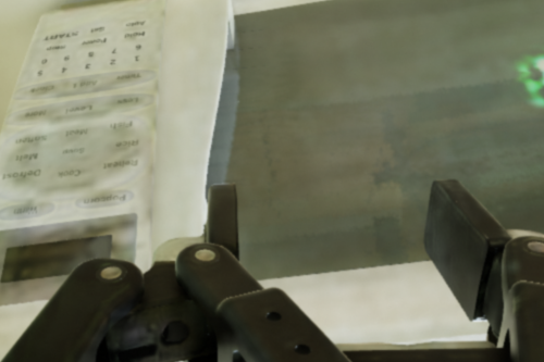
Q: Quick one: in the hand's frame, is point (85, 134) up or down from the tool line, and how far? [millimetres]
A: down 31 millimetres
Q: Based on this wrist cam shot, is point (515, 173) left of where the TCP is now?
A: nope
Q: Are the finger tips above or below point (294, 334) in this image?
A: above
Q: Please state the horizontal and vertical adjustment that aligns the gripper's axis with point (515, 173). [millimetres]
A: right 105 millimetres, then down 31 millimetres
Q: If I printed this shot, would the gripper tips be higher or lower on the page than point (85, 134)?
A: lower
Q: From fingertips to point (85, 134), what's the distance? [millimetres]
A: 197 millimetres
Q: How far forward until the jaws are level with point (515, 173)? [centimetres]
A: 10.0 centimetres
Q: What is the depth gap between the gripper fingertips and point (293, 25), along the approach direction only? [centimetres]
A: 23.7 centimetres
